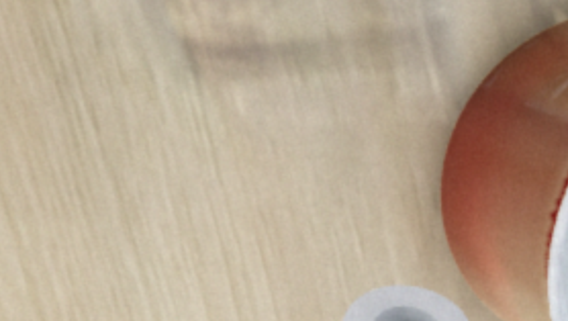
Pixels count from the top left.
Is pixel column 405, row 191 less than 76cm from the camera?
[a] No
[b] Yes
[b]
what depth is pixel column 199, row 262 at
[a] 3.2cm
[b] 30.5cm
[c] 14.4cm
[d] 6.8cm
[b]
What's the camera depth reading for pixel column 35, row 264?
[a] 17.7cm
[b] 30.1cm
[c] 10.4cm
[b]
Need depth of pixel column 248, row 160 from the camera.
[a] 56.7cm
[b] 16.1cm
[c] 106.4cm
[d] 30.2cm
[d]
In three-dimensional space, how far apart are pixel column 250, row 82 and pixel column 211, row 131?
1.6cm.
